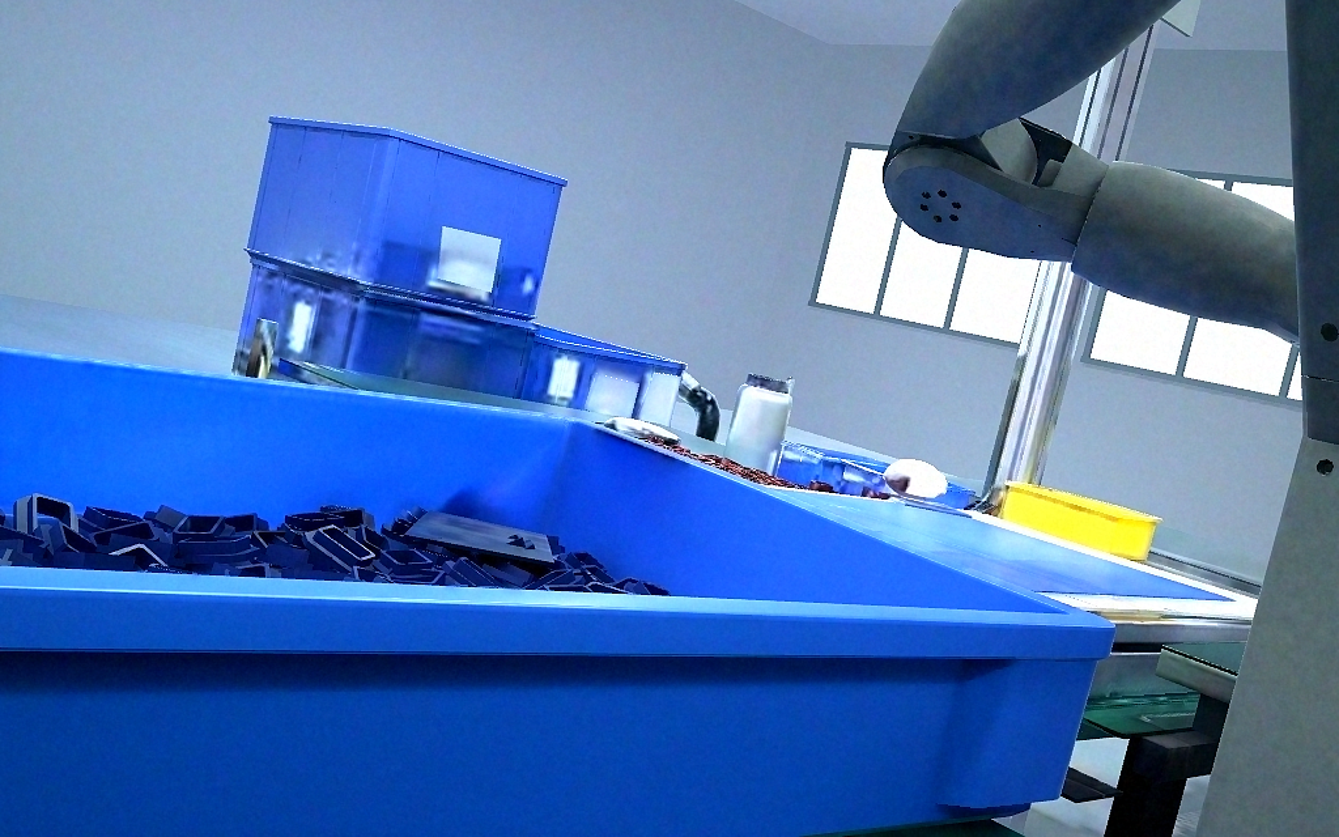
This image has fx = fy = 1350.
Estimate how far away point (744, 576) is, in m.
0.636
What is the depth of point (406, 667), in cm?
32.2
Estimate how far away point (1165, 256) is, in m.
1.044
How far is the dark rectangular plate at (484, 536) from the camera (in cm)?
65.5
